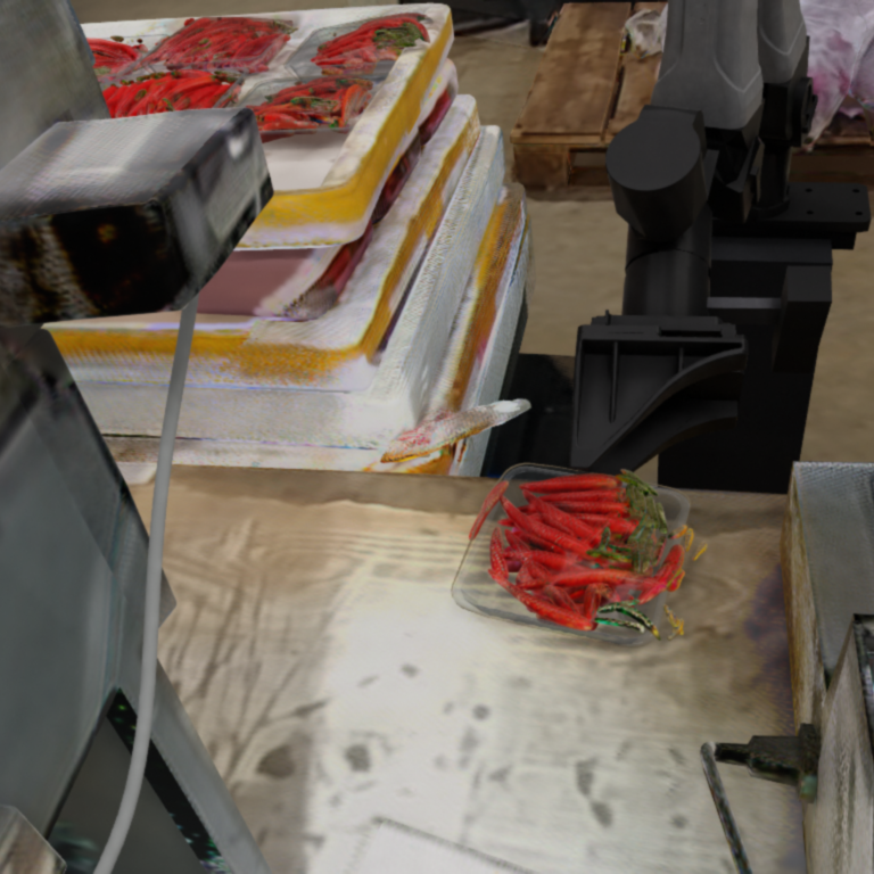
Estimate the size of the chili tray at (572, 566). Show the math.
Actual span ≈ 13.0 cm
Opposite edges: (473, 524), (685, 572)
Apparent span = √((685 − 473)² + (572 − 524)²) = 217 px
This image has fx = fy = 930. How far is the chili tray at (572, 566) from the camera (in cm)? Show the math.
Depth = focal length × actual span / apparent span = 930 × 13.0 / 217 = 55.7 cm
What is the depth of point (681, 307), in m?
0.588
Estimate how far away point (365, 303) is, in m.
0.661
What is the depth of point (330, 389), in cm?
65.4
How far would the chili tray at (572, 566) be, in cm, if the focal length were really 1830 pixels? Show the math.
Depth = focal length × actual span / apparent span = 1830 × 13.0 / 217 = 109.6 cm
